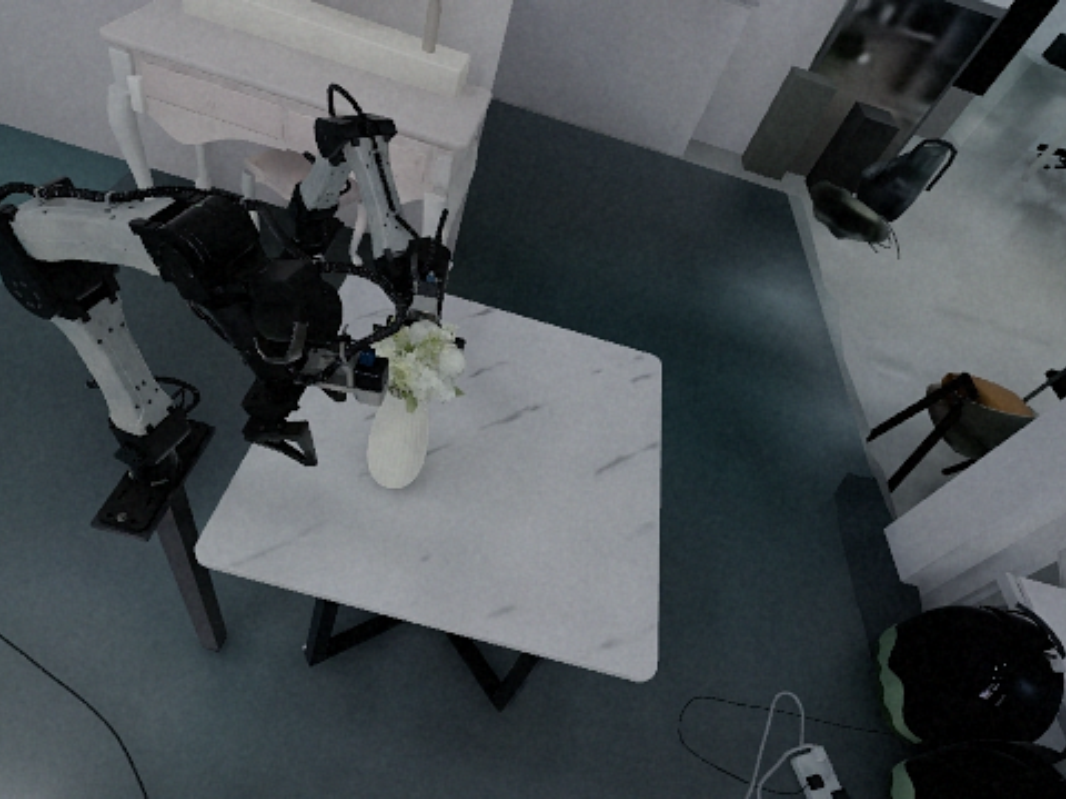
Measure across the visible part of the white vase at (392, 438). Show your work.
Real size ~ 8.6 cm
Opposite edges: (371, 433), (425, 447)
Apparent size = sqrt((425 - 371)**2 + (447 - 433)**2) = 56 px
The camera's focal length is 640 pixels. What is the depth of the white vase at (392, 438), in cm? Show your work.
Depth = focal length * real size / apparent size = 640 * 8.6 / 56 = 98.3 cm
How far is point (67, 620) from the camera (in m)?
1.493
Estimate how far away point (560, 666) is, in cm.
170.4
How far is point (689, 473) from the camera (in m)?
2.263
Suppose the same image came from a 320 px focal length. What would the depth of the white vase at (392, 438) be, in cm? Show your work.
Depth = focal length * real size / apparent size = 320 * 8.6 / 56 = 49.1 cm
